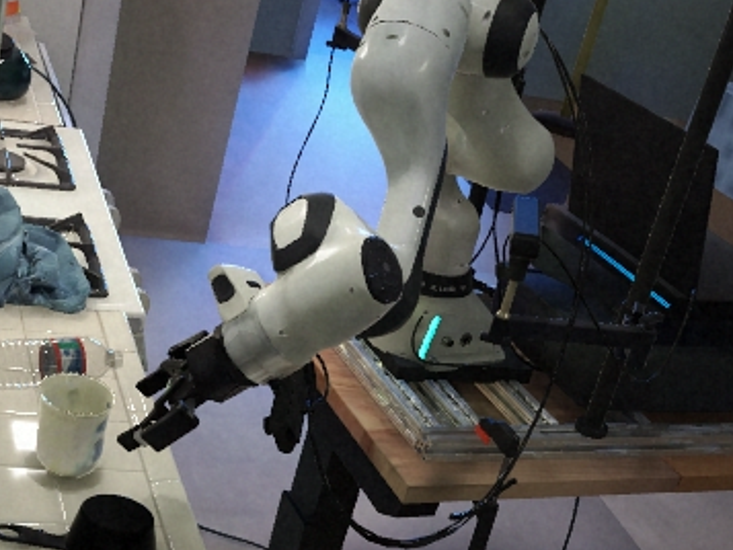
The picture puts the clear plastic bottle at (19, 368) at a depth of 166 cm.
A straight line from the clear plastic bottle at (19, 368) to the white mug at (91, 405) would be 14 cm long.
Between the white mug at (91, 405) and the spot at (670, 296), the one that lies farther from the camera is the spot at (670, 296).
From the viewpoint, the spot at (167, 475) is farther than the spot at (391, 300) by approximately 29 cm.
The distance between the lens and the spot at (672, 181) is 184 cm.
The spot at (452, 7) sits 151 cm from the camera.
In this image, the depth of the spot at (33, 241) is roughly 199 cm.
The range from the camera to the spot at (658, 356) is 202 cm.
